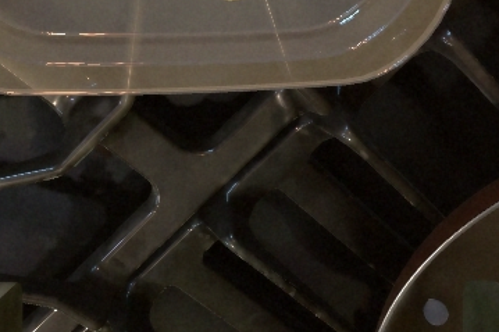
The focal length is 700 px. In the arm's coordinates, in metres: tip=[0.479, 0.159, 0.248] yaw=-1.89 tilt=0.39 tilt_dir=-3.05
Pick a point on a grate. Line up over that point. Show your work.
Grate: at (153, 222)
Going straight down, the gripper lands at: (171, 67)
Gap right in the image ≈ -0.012 m
Gap up in the image ≈ -0.061 m
Image right, in the arm's axes = (cos(yaw), sin(yaw)) = (cos(-1.89), sin(-1.89)) = (-0.314, -0.949)
Image up, in the arm's axes = (-sin(yaw), cos(yaw)) = (0.949, -0.314)
Move = gap right · image right + gap up · image up = -0.012 · (-0.314, -0.949) + (-0.061) · (0.949, -0.314) = (-0.054, 0.031) m
Target = tip + move = (0.479, 0.159) + (-0.054, 0.031) = (0.425, 0.190) m
Distance to move = √((-0.054)² + 0.031²) = 0.062 m
Lined up before moving (within 0.02 m)? 0.062 ≥ 0.02, so no
